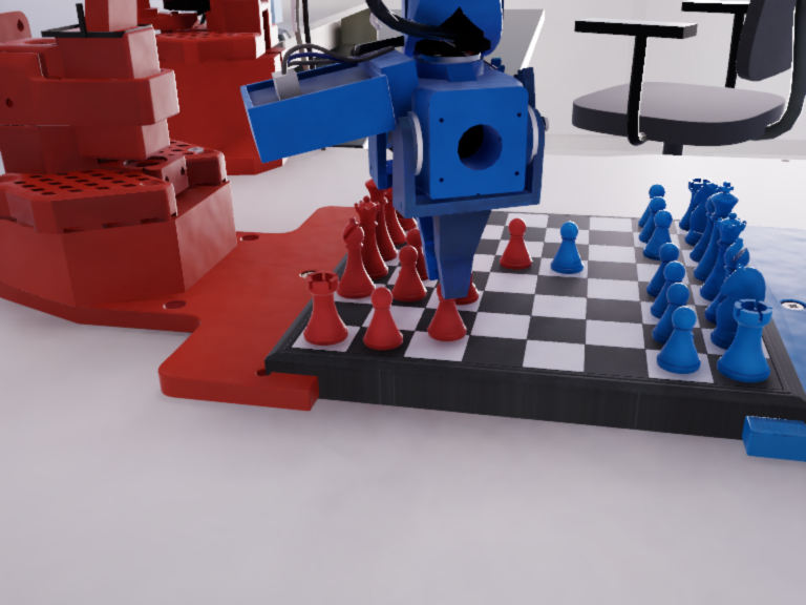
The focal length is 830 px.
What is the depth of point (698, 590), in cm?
21.7
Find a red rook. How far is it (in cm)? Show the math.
Position in the image: (322, 331)
Edges: (325, 270), (325, 345)
Size in pixels = 345 - 270 = 75 px
Real size ~ 2.8 cm
Distance from the camera = focal length * real size / size in pixels = 830 * 2.8 / 75 = 31.0 cm
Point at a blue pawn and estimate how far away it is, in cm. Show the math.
Position in the image: (572, 264)
Edges: (566, 221), (566, 274)
Size in pixels = 274 - 221 = 53 px
Real size ~ 2.3 cm
Distance from the camera = focal length * real size / size in pixels = 830 * 2.3 / 53 = 36.0 cm
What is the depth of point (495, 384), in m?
0.291
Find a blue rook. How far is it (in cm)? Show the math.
Position in the image: (735, 360)
Edges: (742, 382), (746, 299)
Size in pixels = sqrt((746 - 742)**2 + (382 - 299)**2) = 83 px
Real size ~ 2.8 cm
Distance from the camera = focal length * real size / size in pixels = 830 * 2.8 / 83 = 28.0 cm
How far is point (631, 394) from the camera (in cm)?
28.1
